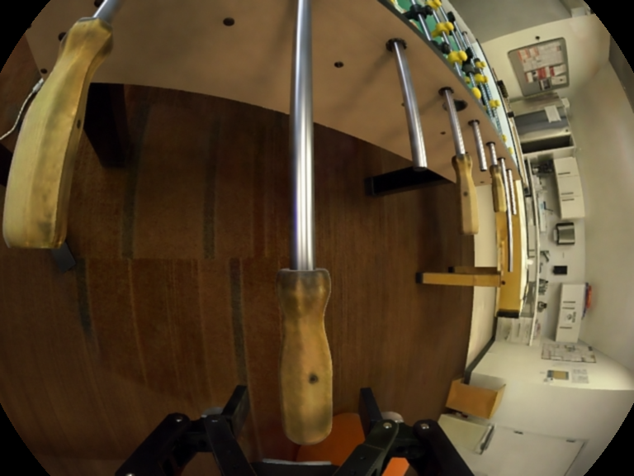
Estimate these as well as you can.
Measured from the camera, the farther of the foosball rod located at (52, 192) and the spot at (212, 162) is the spot at (212, 162).
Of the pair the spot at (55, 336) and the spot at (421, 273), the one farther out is the spot at (421, 273).
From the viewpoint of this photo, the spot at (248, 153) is 97.2 cm away.
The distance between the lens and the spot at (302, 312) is 13.1 cm.
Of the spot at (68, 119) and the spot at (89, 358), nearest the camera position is the spot at (68, 119).
